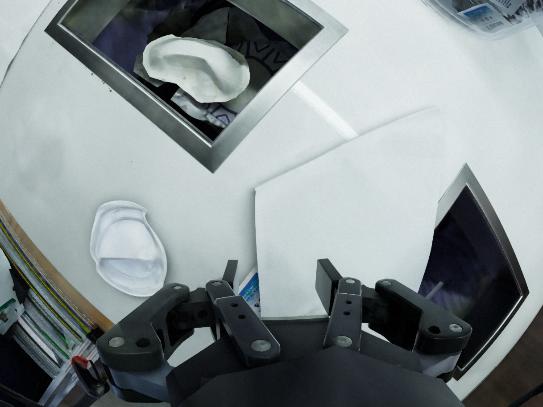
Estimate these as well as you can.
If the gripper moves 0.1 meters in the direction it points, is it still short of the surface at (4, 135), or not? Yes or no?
No.
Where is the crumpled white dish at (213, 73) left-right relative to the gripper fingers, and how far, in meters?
Left by 0.076 meters.
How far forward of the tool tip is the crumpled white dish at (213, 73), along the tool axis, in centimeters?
19.7 centimeters.
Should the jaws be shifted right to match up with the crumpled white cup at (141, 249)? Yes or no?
No.
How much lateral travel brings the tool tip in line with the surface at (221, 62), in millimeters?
Left by 64 millimeters.
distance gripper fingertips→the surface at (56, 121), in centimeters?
26.6 centimeters.
